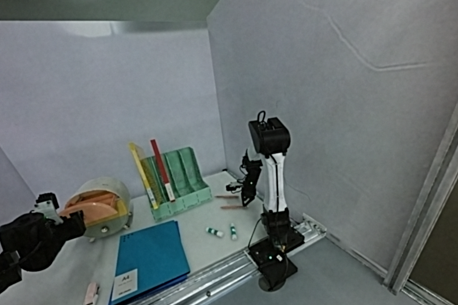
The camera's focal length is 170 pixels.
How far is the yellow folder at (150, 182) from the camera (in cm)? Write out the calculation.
Actual span ≈ 31.6 cm
Opposite edges: (134, 143), (159, 205)
Span in the image = sqrt((159 - 134)^2 + (205 - 143)^2) = 67 px
Distance = focal length * actual span / span in the image = 170 * 31.6 / 67 = 80.2 cm
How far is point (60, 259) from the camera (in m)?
0.72
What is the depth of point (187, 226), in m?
0.80
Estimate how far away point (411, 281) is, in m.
0.46
